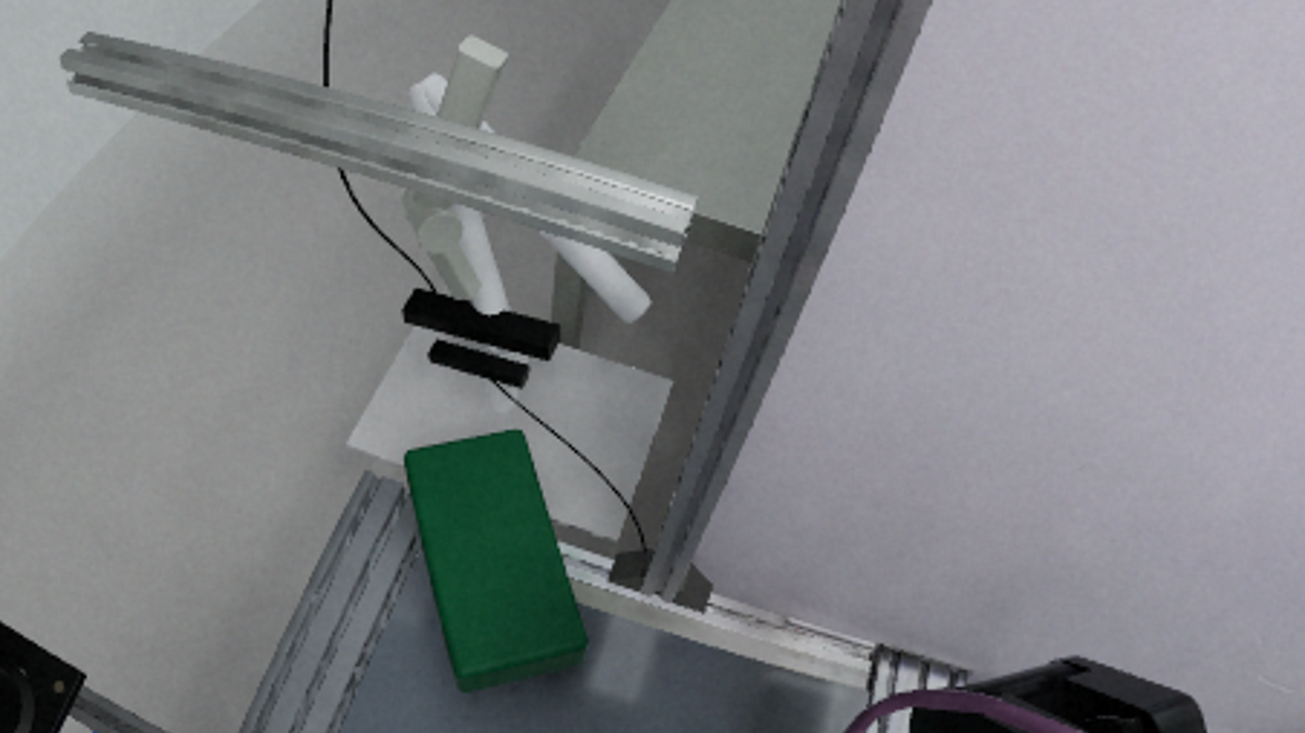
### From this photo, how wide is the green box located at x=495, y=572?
0.109 m

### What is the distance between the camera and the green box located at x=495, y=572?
0.683 m

